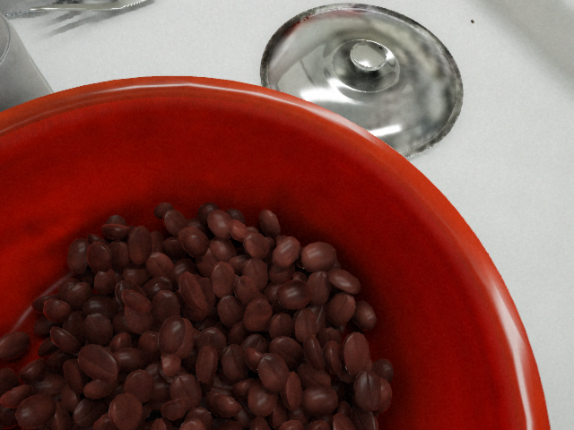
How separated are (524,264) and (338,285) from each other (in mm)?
82

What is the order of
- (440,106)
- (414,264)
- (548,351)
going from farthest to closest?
(440,106), (548,351), (414,264)

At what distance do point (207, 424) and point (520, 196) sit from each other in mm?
144

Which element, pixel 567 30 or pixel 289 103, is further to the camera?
pixel 567 30

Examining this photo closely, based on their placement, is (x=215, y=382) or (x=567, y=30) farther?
(x=567, y=30)

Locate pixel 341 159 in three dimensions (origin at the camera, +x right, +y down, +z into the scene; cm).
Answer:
(1.5, -1.5, 12.4)

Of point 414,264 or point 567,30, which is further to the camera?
point 567,30

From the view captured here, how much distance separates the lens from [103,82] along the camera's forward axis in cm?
12.3

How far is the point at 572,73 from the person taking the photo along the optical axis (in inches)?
8.11

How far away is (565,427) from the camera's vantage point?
147 millimetres

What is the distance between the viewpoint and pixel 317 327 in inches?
5.48

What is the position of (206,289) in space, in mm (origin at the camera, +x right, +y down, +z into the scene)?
(-24, 22, 135)

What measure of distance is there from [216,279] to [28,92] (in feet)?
0.275

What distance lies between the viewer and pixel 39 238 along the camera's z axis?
13.6 cm

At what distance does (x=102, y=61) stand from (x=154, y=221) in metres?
0.091

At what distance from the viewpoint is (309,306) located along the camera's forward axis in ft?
0.461

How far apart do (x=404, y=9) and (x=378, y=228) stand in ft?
0.478

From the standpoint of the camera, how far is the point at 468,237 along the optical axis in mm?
111

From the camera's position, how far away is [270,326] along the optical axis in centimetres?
13.1

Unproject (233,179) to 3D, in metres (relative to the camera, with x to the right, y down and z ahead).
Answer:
(-0.017, -0.011, 0.145)

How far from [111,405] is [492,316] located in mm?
94

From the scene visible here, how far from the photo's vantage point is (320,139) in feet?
0.406

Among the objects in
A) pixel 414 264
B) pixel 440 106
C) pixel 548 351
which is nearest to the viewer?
pixel 414 264
